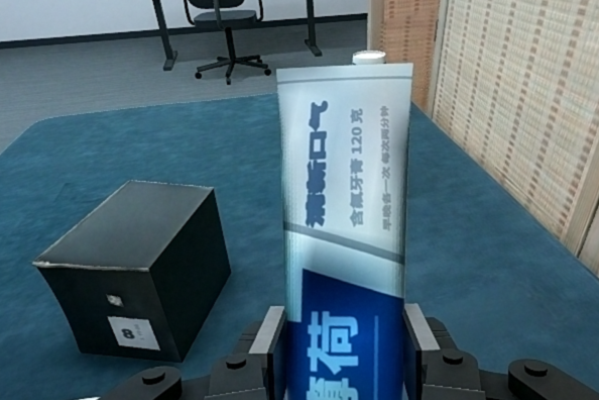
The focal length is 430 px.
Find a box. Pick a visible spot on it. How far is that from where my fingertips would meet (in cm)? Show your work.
Where the fingertips would meet: at (344, 338), depth ≈ 14.7 cm
Box: at (106, 269), depth ≈ 28.6 cm
Ahead = object depth - fingertip depth = 28.6 - 14.7 = 13.9 cm
Right of the fingertips ≈ -15.9 cm
Down from the fingertips ≈ 0.0 cm
Distance = √(ahead² + right² + down²) = √(13.9² + (-15.9)² + 0.0²) = 21.1 cm
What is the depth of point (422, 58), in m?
1.04
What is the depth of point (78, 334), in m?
0.34
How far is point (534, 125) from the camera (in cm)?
51.6
